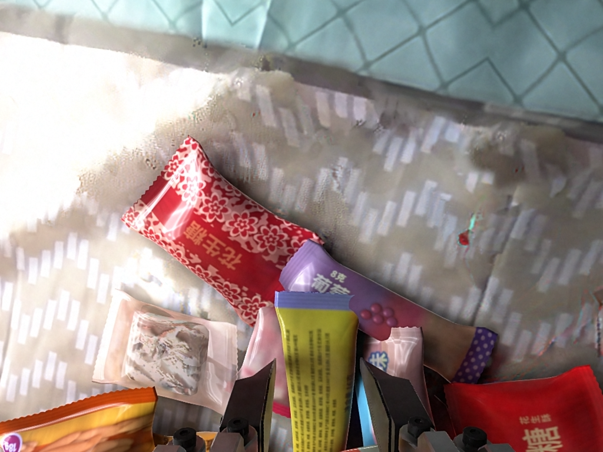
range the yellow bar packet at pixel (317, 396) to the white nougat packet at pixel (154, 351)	0.078 metres
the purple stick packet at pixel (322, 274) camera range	0.175 metres
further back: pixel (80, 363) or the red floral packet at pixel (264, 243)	pixel (80, 363)
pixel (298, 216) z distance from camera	0.186 metres
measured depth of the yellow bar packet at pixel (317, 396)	0.175 metres
